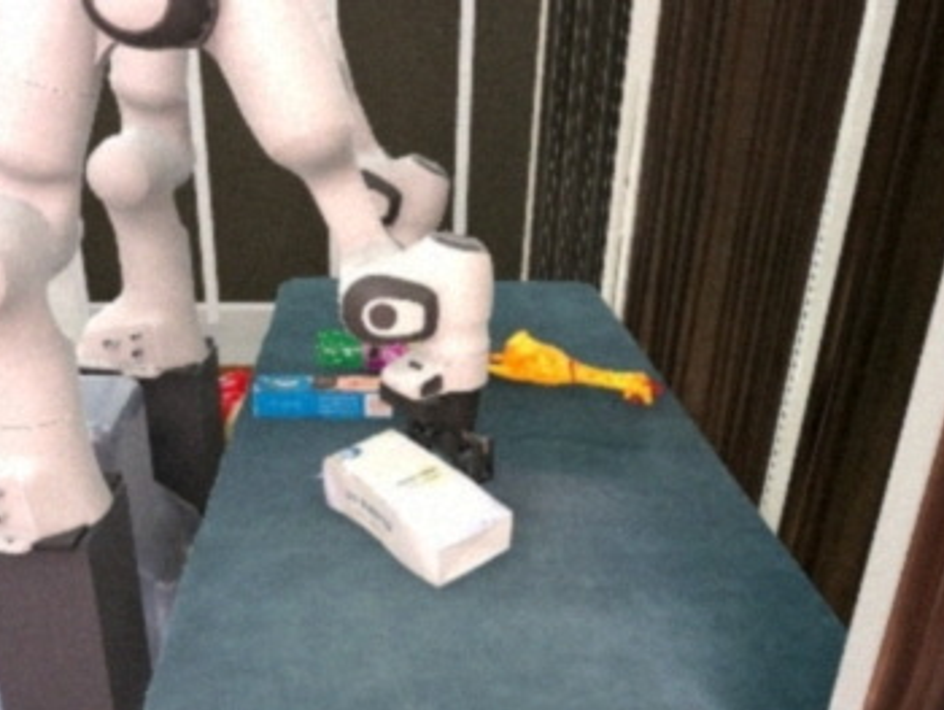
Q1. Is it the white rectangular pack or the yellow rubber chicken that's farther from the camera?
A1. The yellow rubber chicken.

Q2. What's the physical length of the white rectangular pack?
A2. ~0.23 meters.

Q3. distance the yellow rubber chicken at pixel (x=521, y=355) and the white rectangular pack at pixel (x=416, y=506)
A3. ~0.54 meters.

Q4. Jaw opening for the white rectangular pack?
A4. ~0.12 meters.

